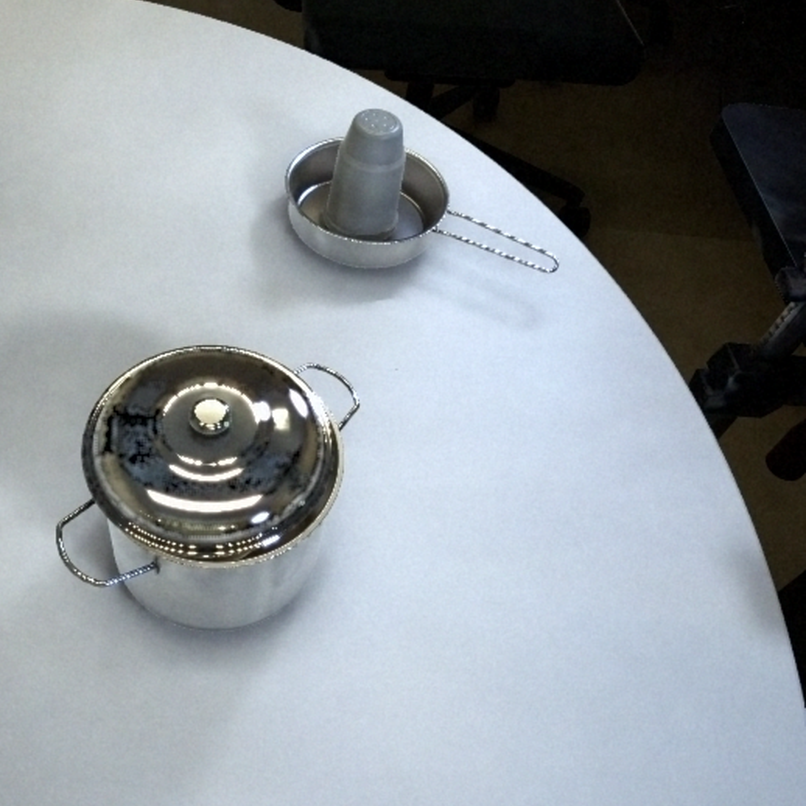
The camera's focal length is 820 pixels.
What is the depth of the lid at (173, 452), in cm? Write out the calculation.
Actual size: about 9.5 cm
Endpoints: (80, 452), (334, 452)
Size in the image = 334 - 80 = 254 px
Distance from the camera = focal length * actual size / size in the image = 820 * 9.5 / 254 = 30.7 cm
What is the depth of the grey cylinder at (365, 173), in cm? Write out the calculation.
Actual size: about 3.9 cm
Endpoints: (334, 169), (402, 178)
Size in the image = sqrt((402 - 334)^2 + (178 - 169)^2) = 69 px
Distance from the camera = focal length * actual size / size in the image = 820 * 3.9 / 69 = 46.3 cm
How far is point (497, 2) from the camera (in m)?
1.20
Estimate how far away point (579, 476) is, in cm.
40.1
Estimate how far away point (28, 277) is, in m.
0.45
